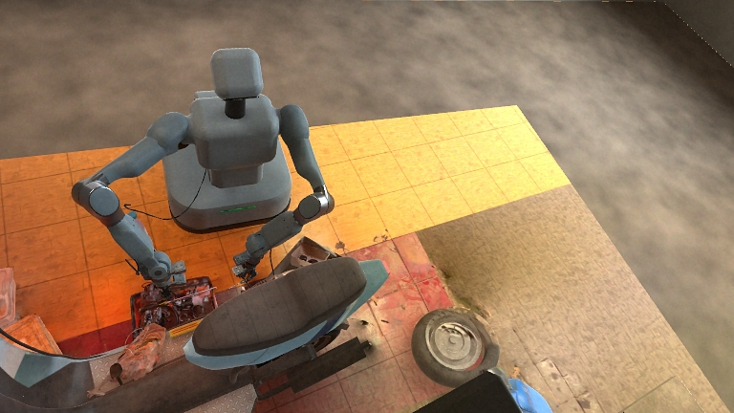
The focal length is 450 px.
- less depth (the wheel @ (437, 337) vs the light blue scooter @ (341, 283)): The light blue scooter
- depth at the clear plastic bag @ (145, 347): 5.1 feet
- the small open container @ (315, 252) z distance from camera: 7.2 feet
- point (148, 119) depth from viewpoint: 8.2 feet
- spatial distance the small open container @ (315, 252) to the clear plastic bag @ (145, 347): 2.8 feet
